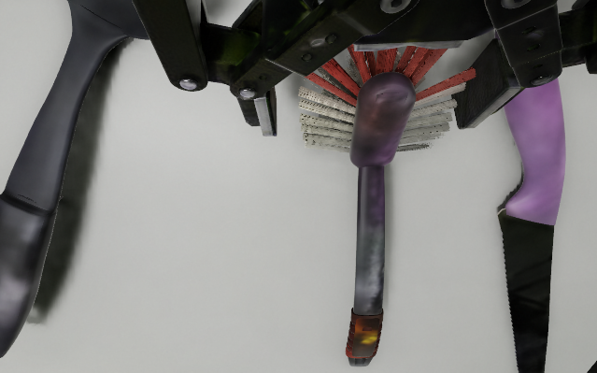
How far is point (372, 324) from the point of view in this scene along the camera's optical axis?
0.22m

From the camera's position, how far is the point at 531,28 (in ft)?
0.26

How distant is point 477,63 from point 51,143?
214 millimetres

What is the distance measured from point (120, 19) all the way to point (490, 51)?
0.17 m

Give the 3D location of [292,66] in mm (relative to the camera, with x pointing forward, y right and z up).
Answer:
(88, -2, 33)

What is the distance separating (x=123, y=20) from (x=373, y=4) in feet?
0.51

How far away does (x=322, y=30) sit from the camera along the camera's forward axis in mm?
75

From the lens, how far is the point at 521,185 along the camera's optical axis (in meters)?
0.21

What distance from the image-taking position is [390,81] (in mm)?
126

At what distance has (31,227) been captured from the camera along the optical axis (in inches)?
7.23

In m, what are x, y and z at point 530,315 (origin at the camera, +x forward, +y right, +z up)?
(0.254, 0.184, -0.102)

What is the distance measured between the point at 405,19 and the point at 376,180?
0.343 feet

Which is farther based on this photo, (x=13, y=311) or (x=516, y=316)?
(x=516, y=316)

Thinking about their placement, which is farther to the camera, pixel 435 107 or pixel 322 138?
pixel 322 138

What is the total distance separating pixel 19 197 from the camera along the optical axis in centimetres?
18.3

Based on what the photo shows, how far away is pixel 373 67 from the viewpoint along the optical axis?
146mm

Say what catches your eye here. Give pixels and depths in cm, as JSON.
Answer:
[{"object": "purple handled utensil", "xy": [540, 191], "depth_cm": 19.8}, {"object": "red bristled utensil", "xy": [371, 114], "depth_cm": 13.6}]

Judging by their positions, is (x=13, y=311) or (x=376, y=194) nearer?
(x=376, y=194)
